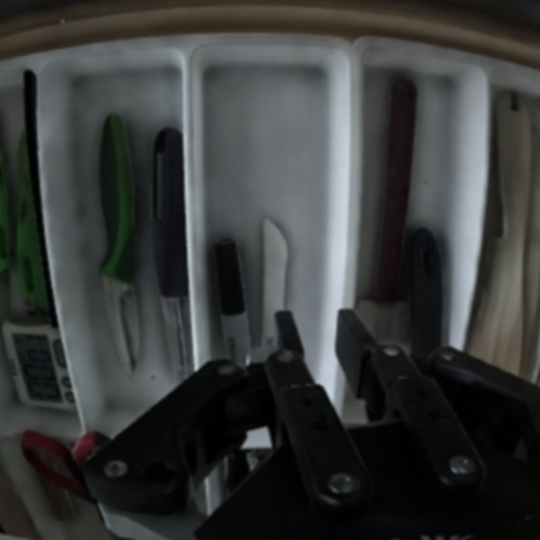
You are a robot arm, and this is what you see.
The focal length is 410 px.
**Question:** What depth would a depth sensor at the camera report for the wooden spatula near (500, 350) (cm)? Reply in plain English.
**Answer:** The camera depth at the wooden spatula near (500, 350) is 28.1 cm.

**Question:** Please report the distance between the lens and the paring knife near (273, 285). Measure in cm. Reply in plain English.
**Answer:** From the lens, the paring knife near (273, 285) is about 28.5 cm away.

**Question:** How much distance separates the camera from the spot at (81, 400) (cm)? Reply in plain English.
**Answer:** The estimated depth of the spot at (81, 400) from the camera is 26.2 cm.

